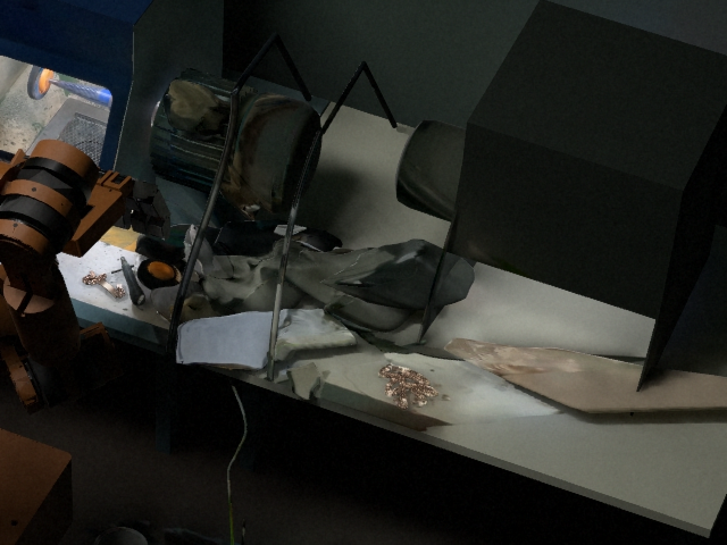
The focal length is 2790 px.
Determine whether pixel (66, 192) is positioned at a distance of less than 600 cm from the camera. Answer in JSON. -> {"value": true}
dist pixel (23, 227) to the grey rag at (399, 279)? Answer in centimetres. Answer in JSON. -> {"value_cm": 106}
How far is the grey rag at (399, 279) from me, looking through this camera? Answer in centimetres. Answer in JSON. -> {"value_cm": 450}
Estimate depth: pixel (250, 279). Answer in centimetres. Answer in JSON. -> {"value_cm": 453}
What depth would a depth sensor at the camera report for pixel (151, 258)? Answer in centimetres. Answer in JSON. -> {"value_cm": 461}
